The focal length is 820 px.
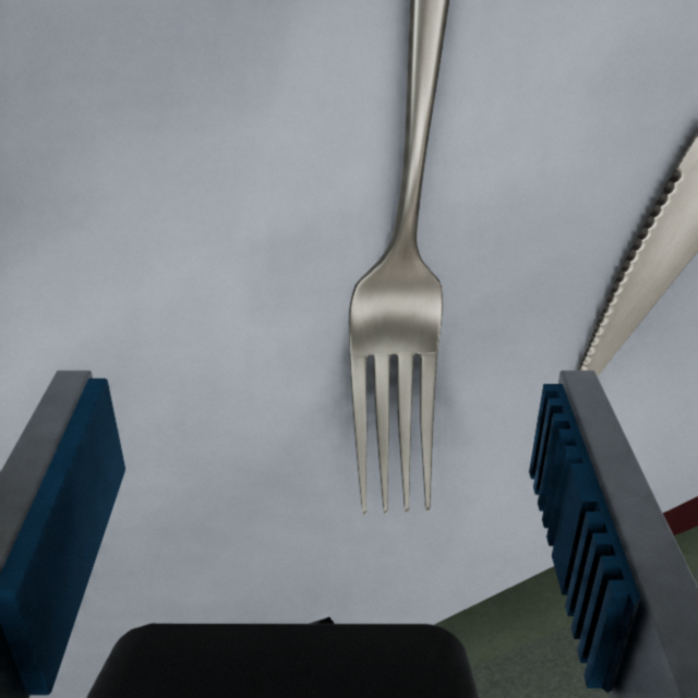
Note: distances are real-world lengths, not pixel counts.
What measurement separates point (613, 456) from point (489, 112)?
91 millimetres

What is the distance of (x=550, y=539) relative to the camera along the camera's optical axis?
0.13 m

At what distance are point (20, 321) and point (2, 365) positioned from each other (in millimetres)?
14

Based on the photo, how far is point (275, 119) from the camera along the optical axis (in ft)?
0.57

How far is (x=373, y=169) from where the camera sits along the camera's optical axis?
0.18m

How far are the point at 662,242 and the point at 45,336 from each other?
15.3 cm

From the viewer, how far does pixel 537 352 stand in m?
0.22

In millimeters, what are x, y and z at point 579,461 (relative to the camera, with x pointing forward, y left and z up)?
(124, -35, -17)

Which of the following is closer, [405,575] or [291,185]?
[291,185]

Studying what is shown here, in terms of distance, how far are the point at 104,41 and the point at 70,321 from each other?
6.7cm

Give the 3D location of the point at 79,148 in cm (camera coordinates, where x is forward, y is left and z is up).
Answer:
(17.2, 5.7, 4.2)

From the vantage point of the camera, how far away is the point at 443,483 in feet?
0.80

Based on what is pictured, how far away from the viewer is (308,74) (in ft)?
0.56

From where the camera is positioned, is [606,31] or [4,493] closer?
[4,493]

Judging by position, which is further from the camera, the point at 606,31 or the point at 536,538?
the point at 536,538

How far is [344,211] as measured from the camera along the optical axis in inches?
7.45

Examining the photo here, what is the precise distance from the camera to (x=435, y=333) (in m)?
0.21
